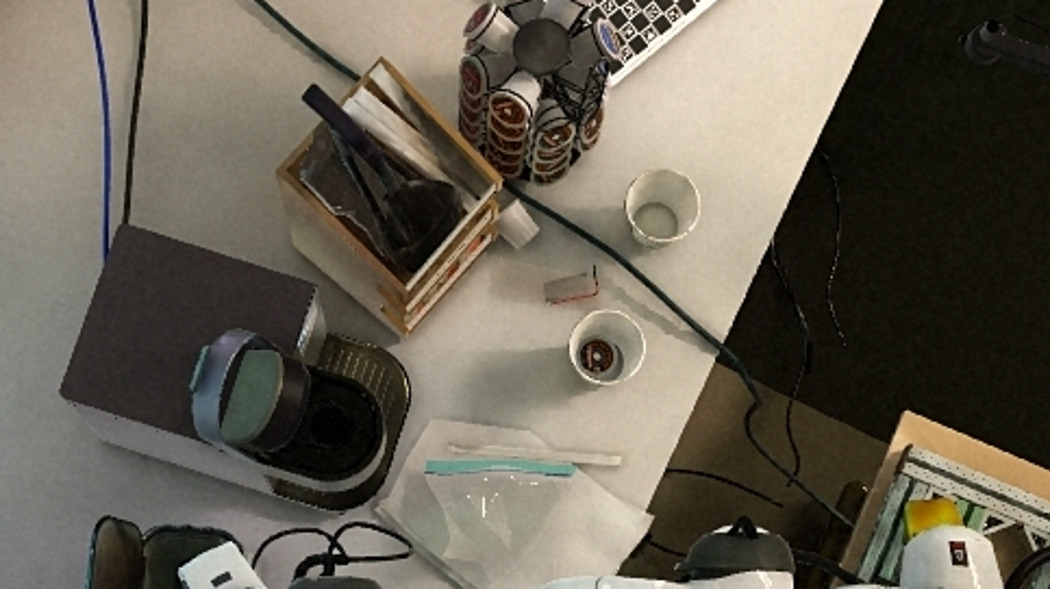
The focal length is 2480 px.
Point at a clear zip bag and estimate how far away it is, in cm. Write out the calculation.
Pixel: (481, 529)
Endpoints: (501, 461), (501, 579)
Apparent span = 579 - 461 = 118 px
Physical span ~ 13.9 cm
Depth = focal length * physical span / apparent span = 2480 * 13.9 / 118 = 292.1 cm
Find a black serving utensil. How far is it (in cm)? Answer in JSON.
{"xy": [429, 214], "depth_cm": 268.6}
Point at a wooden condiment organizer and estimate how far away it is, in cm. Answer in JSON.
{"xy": [340, 233], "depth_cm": 264.9}
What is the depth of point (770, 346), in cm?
389.2
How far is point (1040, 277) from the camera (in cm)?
392.7
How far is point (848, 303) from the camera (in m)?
3.91
